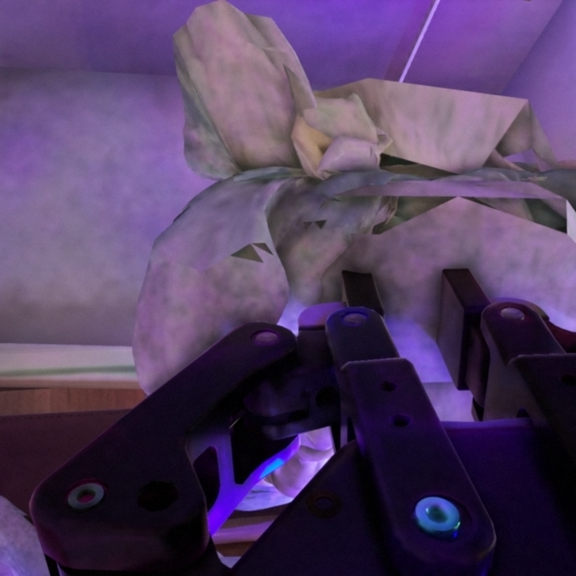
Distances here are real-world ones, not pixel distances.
1. So how far is the spot at pixel (187,128) from the spot at pixel (488,501)?
4.6 inches
2. Depth reading at the spot at pixel (231,107)?
6.5 inches
3. Please estimate how far the spot at pixel (76,377) lies from the spot at pixel (284,404).
45.5 inches
4. The spot at pixel (231,107) and the spot at pixel (445,251): distance?
2.7 inches
5. Find which of the spot at pixel (302,376) and the spot at pixel (187,128) lies farther from the camera.
the spot at pixel (187,128)
